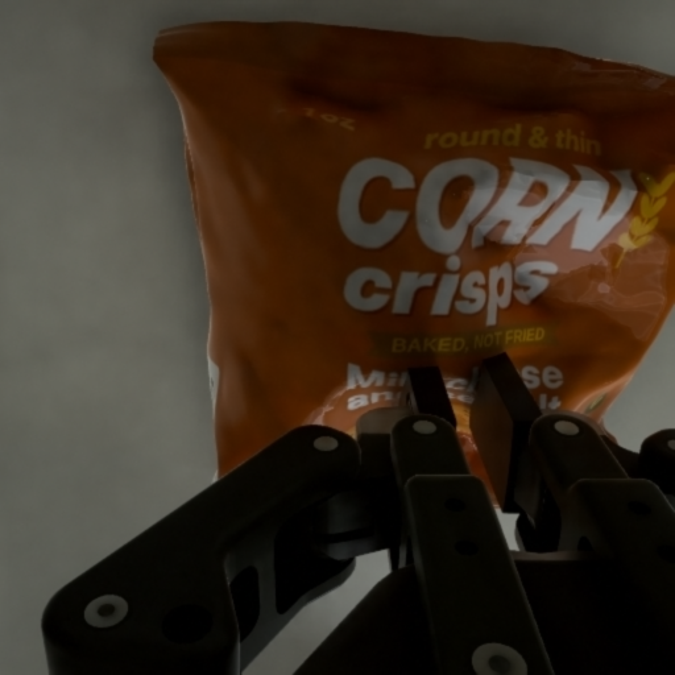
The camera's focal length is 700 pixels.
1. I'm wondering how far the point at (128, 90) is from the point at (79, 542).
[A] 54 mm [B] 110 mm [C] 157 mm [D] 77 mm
C
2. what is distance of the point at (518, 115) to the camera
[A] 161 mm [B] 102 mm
A
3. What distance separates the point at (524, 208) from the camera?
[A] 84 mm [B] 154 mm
B
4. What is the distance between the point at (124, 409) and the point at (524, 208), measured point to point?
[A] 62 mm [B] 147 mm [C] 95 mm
B
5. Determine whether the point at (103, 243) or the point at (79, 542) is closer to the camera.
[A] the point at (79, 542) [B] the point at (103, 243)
B
